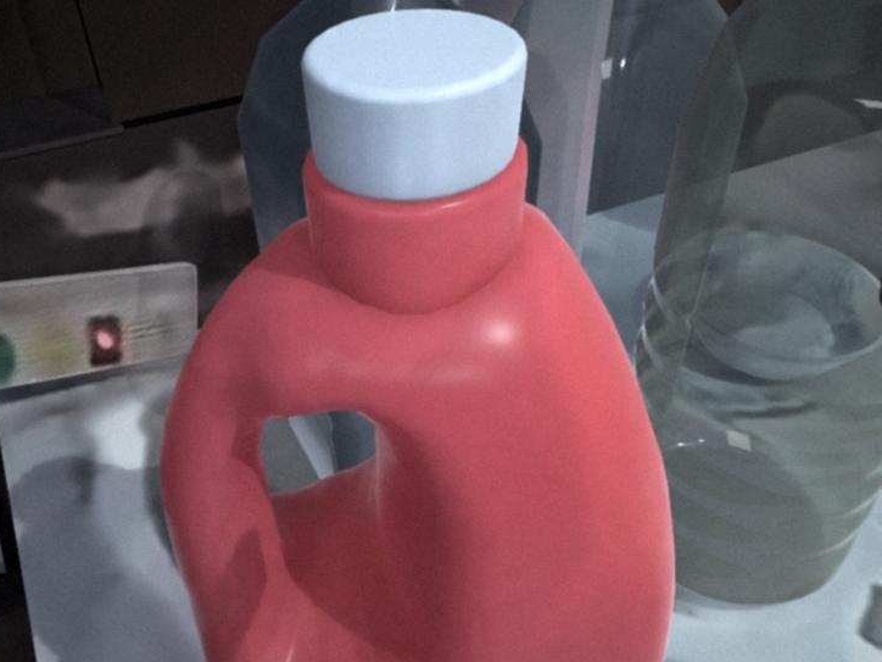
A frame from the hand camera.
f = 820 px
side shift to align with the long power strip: Left: 17 cm.
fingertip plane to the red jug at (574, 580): 4 cm.
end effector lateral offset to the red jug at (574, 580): Right: 3 cm.
